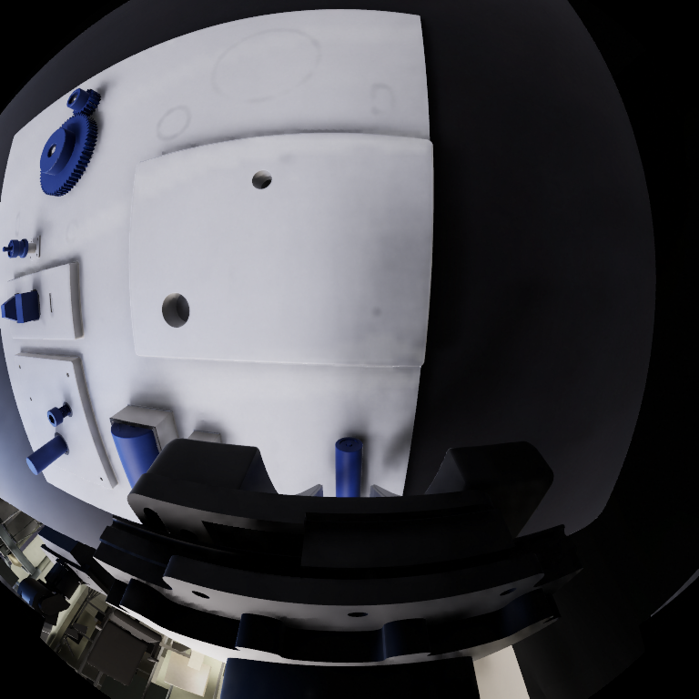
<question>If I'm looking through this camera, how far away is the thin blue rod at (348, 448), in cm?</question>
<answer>14.4 centimetres</answer>
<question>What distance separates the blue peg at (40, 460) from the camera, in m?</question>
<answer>0.121 metres</answer>
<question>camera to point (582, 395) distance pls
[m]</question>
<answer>0.158 metres</answer>
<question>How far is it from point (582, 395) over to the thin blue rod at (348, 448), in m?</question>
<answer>0.167 metres</answer>
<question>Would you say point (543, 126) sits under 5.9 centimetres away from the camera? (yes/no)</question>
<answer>no</answer>
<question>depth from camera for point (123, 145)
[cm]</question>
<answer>10.9 centimetres</answer>
